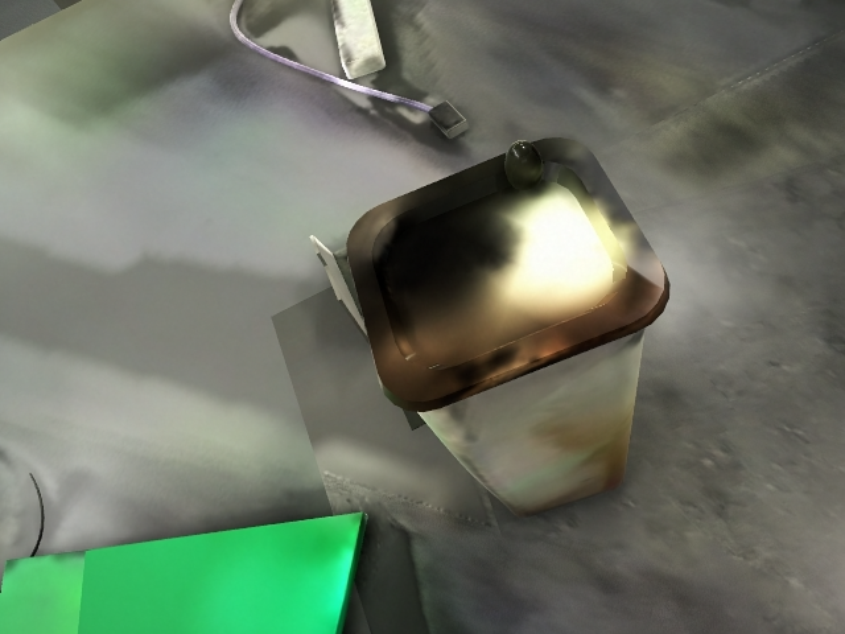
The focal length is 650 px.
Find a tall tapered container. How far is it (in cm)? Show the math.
Pixel: (431, 267)
Edge pixels: (363, 319), (631, 215)
Size in pixels = sqrt((631 - 363)^2 + (319 - 215)^2) = 287 px
True size ≈ 12.7 cm
Distance from the camera = focal length * true size / size in pixels = 650 * 12.7 / 287 = 28.8 cm
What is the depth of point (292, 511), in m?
0.572
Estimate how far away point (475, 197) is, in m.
0.318
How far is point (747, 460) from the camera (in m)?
0.494
